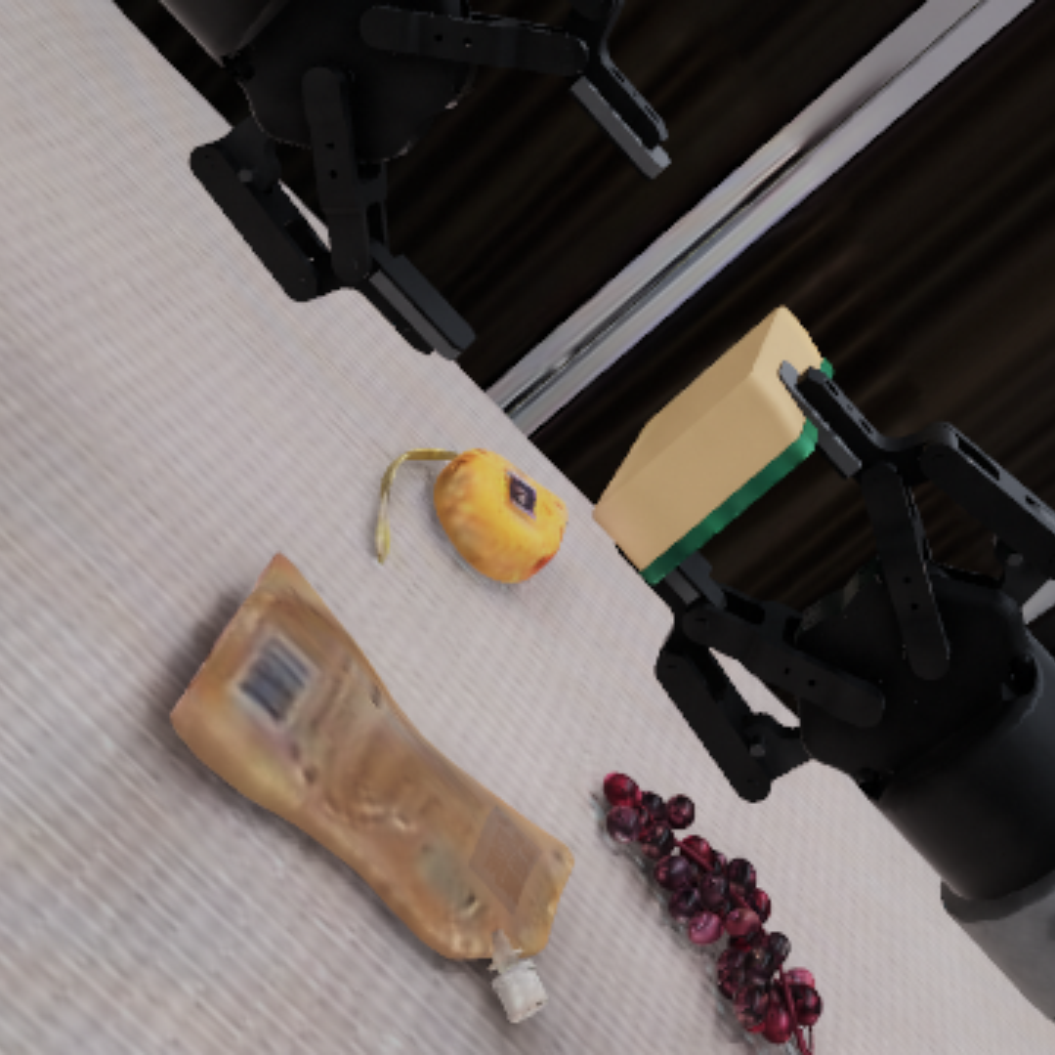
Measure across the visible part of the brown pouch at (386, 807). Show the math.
Physical span ≈ 18.0 cm
Edge pixels: (219, 634), (530, 955)
Apparent span = √((530 − 219)² + (955 − 634)²) = 447 px
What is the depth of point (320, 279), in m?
0.523
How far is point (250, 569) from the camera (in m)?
0.667
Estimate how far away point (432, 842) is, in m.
0.613
